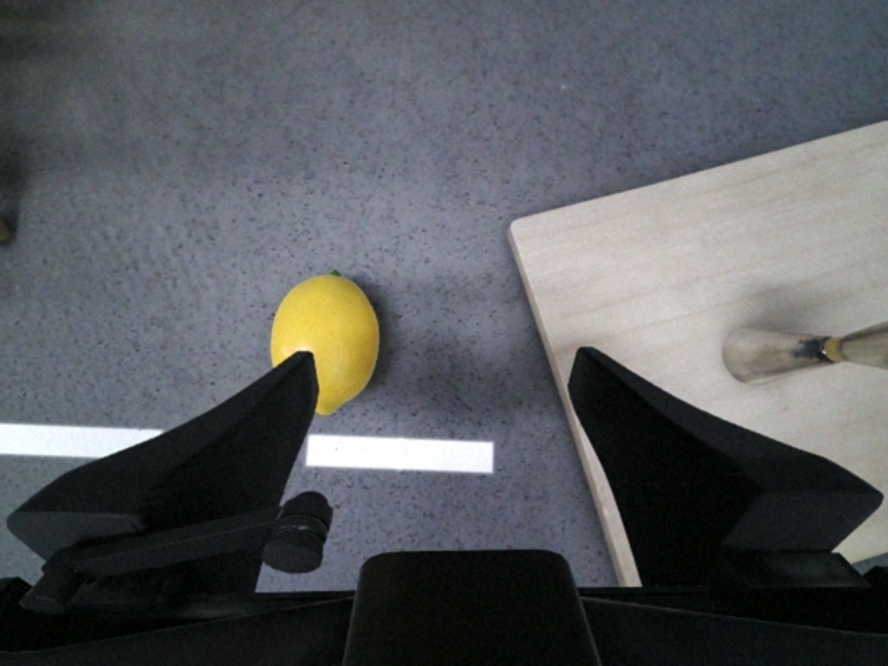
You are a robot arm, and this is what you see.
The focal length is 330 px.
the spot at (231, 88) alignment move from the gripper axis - left by 17 cm; up by 11 cm
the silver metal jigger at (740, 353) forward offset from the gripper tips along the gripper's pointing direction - 7 cm
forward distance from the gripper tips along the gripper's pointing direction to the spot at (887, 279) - 11 cm
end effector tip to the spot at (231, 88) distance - 32 cm
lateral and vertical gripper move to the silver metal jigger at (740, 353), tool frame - right by 19 cm; down by 4 cm
